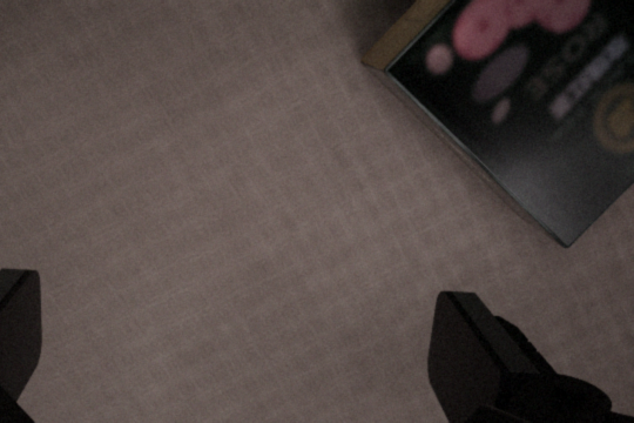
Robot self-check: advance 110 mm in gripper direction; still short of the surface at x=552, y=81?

no

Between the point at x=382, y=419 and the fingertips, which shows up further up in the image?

the fingertips

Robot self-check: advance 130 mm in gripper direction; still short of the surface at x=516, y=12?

no

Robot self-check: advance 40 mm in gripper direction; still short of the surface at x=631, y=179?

yes

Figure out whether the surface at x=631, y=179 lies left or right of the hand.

right

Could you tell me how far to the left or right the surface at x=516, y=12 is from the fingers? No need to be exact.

right by 3 in

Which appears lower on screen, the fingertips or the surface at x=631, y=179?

the fingertips

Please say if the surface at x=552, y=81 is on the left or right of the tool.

right

